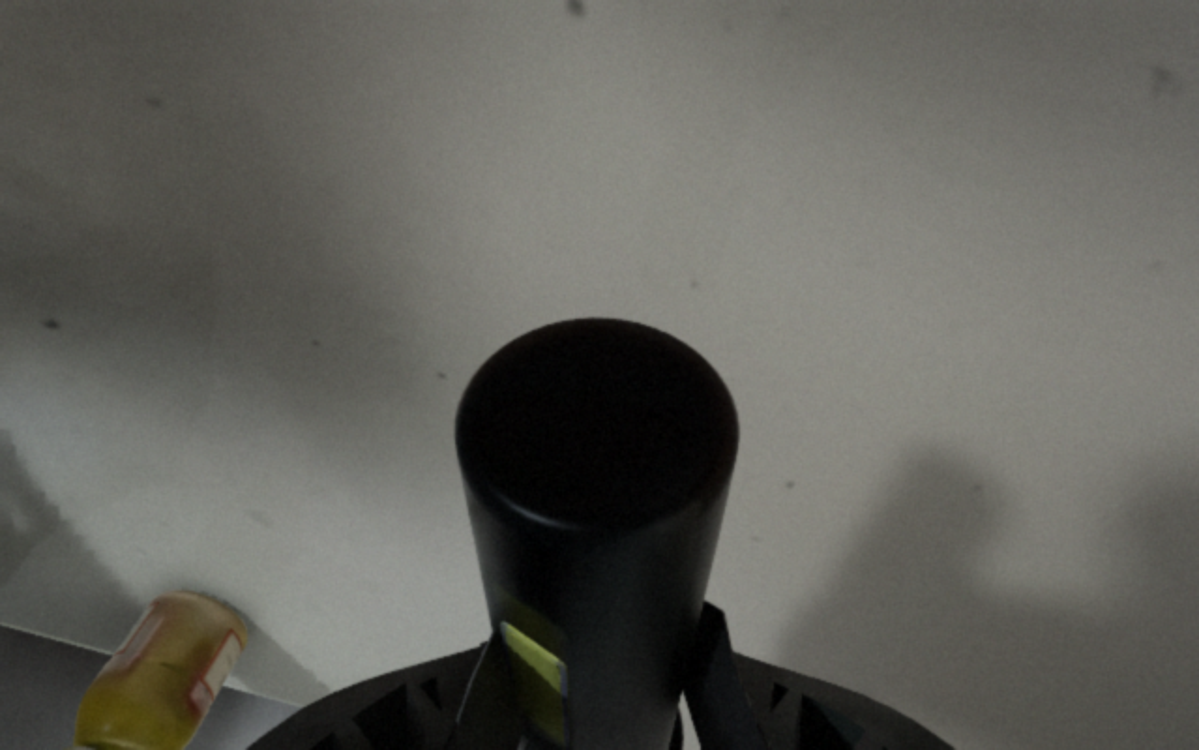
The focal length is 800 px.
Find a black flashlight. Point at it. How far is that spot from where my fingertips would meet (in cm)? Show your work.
Where the fingertips would meet: pixel (594, 622), depth: about 12.1 cm
Black flashlight: pixel (583, 510), depth: about 6.5 cm
Forward = object depth - fingertip depth = 6.5 - 12.1 = -5.6 cm
Right of the fingertips: about -0.1 cm
Down from the fingertips: about -2.6 cm
Distance = sqrt(forward^2 + right^2 + down^2) = sqrt((-5.6)^2 + (-0.1)^2 + (-2.6)^2) = 6.2 cm
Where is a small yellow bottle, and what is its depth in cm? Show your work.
Location: (175, 696)
Opposite edges: (112, 658), (207, 713)
Size in pixels = sqrt((207 - 112)^2 + (713 - 658)^2) = 110 px
Physical size: about 4.0 cm
Distance from the camera = focal length * physical size / size in pixels = 800 * 4.0 / 110 = 29.1 cm
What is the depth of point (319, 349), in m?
0.232
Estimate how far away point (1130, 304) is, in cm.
18.1
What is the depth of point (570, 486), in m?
0.067
